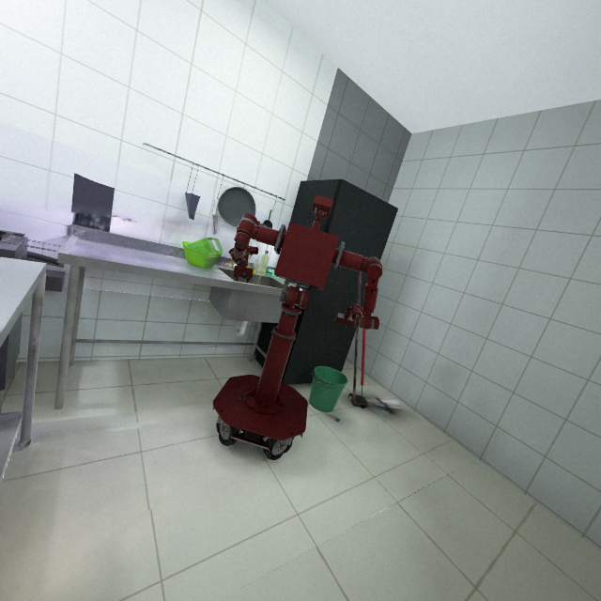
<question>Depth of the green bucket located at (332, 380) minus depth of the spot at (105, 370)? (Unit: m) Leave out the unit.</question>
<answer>0.45</answer>
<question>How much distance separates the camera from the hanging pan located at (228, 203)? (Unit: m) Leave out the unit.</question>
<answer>2.17</answer>
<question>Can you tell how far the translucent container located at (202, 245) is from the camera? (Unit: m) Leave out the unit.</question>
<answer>1.87</answer>
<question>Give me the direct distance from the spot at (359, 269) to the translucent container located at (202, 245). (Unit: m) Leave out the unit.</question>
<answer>1.08</answer>
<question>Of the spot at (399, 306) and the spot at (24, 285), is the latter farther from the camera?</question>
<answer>Nope.</answer>
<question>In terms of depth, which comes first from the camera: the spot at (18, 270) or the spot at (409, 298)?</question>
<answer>spot at (18, 270)</answer>
